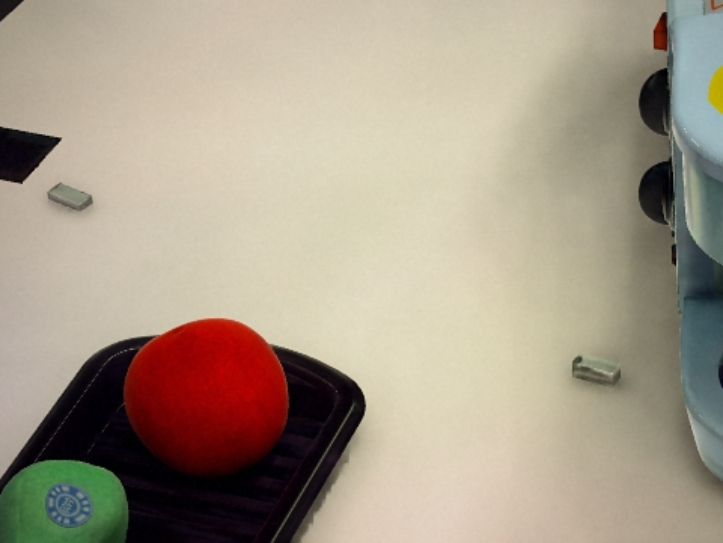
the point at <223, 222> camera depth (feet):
5.4
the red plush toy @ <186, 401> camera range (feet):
4.6
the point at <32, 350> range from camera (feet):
5.1
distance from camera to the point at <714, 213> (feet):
4.3
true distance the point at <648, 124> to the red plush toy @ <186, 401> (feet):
0.9
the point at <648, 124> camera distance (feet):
4.7
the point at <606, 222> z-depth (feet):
5.3
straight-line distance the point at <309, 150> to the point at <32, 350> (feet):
0.8
